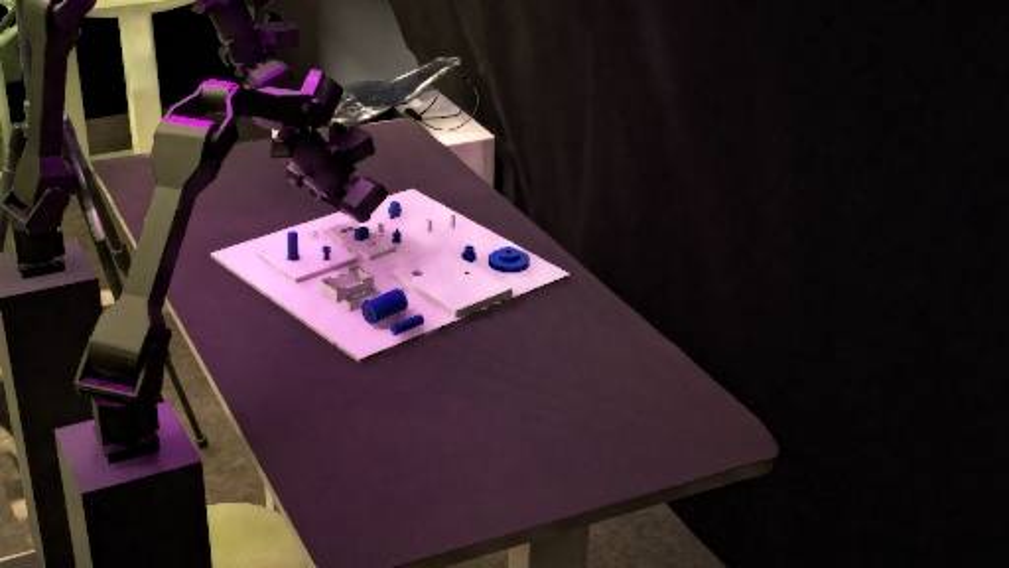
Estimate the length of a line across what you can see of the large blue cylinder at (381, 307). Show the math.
Actual size ≈ 6.5 cm
Edge pixels: (362, 316), (405, 297)
Size in pixels = √((405 − 362)² + (316 − 297)²) = 47 px
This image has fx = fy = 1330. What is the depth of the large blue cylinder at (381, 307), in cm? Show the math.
Distance = focal length × actual size ÷ size in pixels = 1330 × 6.5 ÷ 47 = 183.9 cm
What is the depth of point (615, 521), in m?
2.823
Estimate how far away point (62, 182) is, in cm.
190.4
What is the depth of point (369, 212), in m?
1.908
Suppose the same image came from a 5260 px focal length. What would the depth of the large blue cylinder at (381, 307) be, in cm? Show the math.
Distance = focal length × actual size ÷ size in pixels = 5260 × 6.5 ÷ 47 = 727.4 cm
